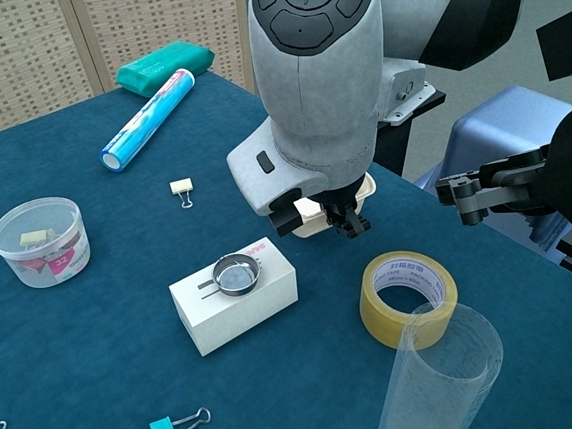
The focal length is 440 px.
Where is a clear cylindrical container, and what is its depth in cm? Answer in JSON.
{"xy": [434, 365], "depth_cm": 36.2}
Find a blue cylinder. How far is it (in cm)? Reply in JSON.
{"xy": [158, 114], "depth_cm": 79.2}
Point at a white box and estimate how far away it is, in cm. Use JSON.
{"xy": [206, 322], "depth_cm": 44.3}
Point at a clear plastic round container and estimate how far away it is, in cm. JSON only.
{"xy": [36, 276], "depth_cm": 53.5}
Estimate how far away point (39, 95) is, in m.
1.205
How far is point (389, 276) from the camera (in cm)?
52.1
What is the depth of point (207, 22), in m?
1.374
